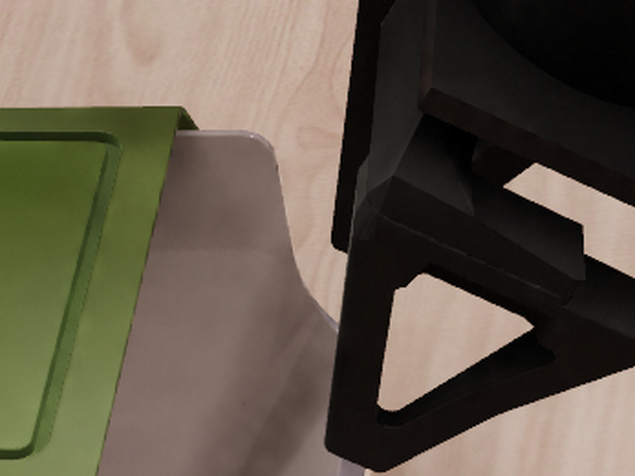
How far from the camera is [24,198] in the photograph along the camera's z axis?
754 mm

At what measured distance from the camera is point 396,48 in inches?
27.25

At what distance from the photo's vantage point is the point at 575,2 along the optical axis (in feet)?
2.163

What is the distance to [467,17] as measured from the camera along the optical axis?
0.670 meters

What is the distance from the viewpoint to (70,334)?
71.6 cm

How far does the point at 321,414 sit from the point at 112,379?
0.382ft

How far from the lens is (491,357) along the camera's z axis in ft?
2.290

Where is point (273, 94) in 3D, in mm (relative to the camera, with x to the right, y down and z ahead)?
(-13, -43, 1013)

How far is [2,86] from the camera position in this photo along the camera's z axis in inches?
40.38

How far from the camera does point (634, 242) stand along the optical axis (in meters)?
0.941

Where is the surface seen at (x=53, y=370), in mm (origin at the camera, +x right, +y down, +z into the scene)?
(-55, 28, 706)

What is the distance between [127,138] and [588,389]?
177mm

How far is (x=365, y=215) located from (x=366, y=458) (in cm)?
7.8

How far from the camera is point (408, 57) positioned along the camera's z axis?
2.240 feet

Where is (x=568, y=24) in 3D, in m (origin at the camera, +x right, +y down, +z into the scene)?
(0.049, -0.042, 0.662)
